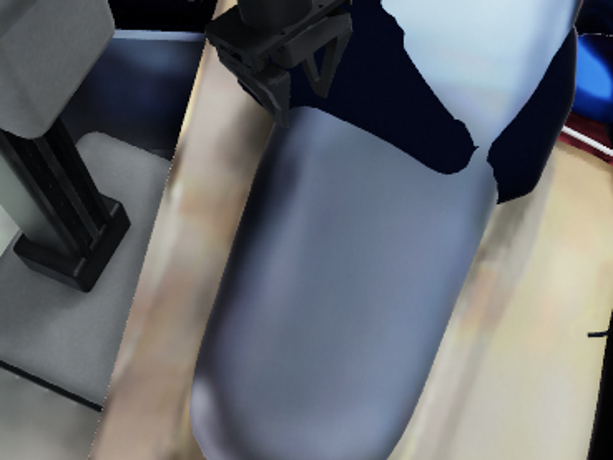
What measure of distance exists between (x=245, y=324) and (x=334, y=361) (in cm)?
8.3

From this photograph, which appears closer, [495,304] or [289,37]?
[289,37]

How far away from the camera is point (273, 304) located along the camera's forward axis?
0.616 m

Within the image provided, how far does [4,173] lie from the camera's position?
37.89 inches

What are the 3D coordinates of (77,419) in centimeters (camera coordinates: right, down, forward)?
(-44.5, 36.9, 138.0)

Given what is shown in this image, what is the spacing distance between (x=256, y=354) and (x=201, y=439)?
0.270 feet

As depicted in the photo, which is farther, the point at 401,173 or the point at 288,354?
the point at 401,173

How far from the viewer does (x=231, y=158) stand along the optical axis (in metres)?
0.805

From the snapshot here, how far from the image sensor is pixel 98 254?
124.4 cm

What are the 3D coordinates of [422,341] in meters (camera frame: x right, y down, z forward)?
(0.100, 0.096, 0.603)

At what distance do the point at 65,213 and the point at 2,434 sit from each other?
1.818 ft

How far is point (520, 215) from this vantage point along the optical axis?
0.786 meters

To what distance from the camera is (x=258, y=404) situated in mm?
578

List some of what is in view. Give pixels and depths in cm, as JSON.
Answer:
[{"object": "grey padded ironing board", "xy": [318, 409], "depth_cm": 57.6}]

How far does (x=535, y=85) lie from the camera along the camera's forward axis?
0.739m

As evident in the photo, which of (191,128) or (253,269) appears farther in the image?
(191,128)

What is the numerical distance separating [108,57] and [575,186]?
2.863 ft

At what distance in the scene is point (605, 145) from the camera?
808mm
